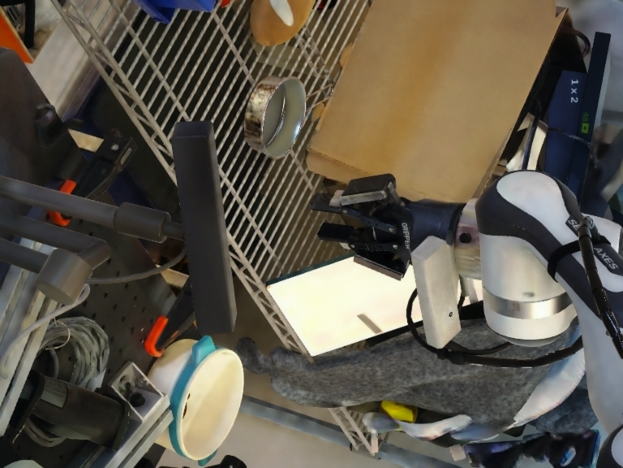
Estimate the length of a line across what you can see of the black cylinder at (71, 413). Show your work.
True size ≈ 5.2 cm
Opposite edges: (64, 437), (80, 386)
Size in the image = √((80 - 64)² + (437 - 386)²) = 53 px
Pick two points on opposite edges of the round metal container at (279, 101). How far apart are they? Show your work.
True size ≈ 9.8 cm
Opposite edges: (250, 147), (300, 82)
Size in the image = √((300 - 250)² + (147 - 82)²) = 82 px
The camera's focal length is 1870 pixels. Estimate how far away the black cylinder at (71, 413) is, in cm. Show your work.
Distance from the camera = focal length × true size / size in the image = 1870 × 5.2 / 53 = 183.5 cm
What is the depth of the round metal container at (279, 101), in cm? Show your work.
Distance from the camera = focal length × true size / size in the image = 1870 × 9.8 / 82 = 223.5 cm
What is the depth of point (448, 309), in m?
2.01
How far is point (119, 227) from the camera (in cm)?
147.5
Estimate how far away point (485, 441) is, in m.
2.76
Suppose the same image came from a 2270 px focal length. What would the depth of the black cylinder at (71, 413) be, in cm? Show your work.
Distance from the camera = focal length × true size / size in the image = 2270 × 5.2 / 53 = 222.7 cm
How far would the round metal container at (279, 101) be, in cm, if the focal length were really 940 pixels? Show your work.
Distance from the camera = focal length × true size / size in the image = 940 × 9.8 / 82 = 112.3 cm
